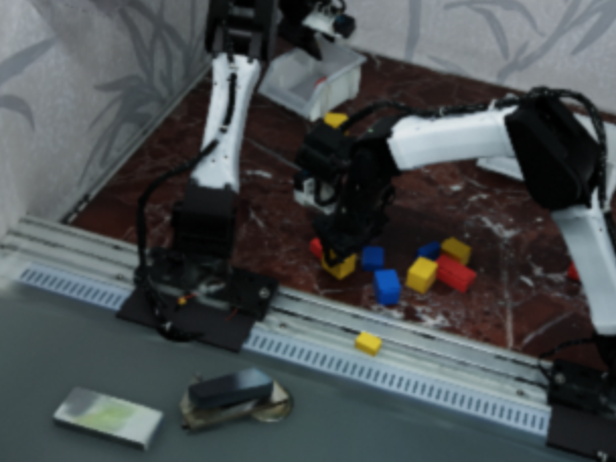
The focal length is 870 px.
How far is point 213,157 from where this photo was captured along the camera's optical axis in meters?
1.228

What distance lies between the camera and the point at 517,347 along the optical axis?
125.1 centimetres

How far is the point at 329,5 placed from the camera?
1480 millimetres

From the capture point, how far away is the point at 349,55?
168.6 cm

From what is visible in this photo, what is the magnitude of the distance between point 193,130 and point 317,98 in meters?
0.229

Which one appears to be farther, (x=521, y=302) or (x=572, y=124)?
(x=521, y=302)

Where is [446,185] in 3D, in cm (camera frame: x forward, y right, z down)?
(152.0, 24.5, -8.1)

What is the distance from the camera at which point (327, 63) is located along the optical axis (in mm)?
1740

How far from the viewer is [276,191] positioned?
1.486m

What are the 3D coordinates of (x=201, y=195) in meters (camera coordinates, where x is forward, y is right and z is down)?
(1.219, -0.143, -0.050)

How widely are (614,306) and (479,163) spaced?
0.522 metres

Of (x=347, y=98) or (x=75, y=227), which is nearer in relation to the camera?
(x=75, y=227)

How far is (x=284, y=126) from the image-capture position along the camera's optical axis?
1.625m

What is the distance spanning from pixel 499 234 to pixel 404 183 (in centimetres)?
19.5

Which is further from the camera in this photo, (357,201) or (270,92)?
(270,92)

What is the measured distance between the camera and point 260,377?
1.110 meters

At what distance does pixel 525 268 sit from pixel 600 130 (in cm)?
42.0
